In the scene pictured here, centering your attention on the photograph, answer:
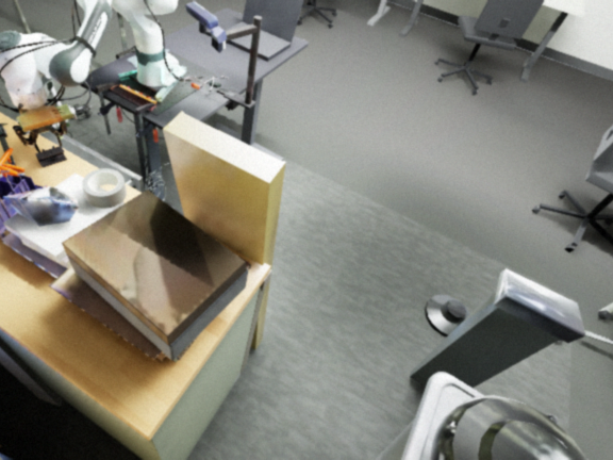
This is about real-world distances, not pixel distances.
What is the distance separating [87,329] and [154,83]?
1.187 metres

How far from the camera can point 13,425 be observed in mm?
1458

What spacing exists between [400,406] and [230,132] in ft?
6.653

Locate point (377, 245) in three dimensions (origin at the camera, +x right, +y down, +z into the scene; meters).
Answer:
(0.438, 0.096, 2.491)

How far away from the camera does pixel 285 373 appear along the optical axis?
1849mm

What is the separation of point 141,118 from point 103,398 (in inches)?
46.17

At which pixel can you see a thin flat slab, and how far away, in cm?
[63, 282], 84.9 cm

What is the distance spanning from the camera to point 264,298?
4.518ft

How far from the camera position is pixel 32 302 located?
2.842 feet

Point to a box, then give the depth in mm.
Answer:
(186,266), 810 mm

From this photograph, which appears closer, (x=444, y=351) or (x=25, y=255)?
(x=25, y=255)

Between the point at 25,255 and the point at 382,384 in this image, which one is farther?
the point at 382,384

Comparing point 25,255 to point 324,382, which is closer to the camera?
point 25,255

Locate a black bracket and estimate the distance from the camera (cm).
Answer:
[54, 154], 112.7 cm

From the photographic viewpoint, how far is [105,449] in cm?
148.5

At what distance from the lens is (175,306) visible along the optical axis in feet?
2.455

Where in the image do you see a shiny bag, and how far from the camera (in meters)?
[45,208], 0.887 meters

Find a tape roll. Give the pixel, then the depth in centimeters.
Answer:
(92, 177), 99.1 centimeters

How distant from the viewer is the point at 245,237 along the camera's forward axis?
996 mm

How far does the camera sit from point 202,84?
5.713 feet

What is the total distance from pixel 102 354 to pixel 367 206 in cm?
210.9

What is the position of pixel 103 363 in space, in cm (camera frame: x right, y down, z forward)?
(-45.1, 29.7, 82.1)
